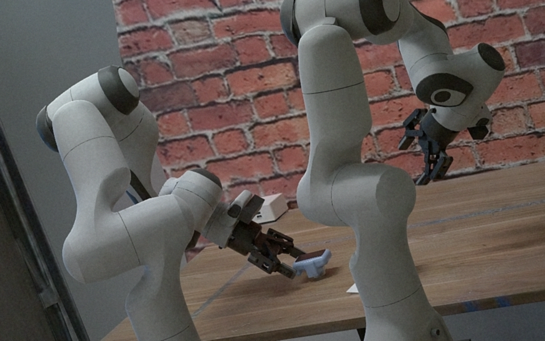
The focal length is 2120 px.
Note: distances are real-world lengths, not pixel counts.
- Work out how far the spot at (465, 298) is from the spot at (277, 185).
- 1.09 m
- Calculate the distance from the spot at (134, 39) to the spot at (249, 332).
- 1.07 m
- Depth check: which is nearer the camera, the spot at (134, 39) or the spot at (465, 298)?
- the spot at (465, 298)
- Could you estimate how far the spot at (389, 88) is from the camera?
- 4.83 m
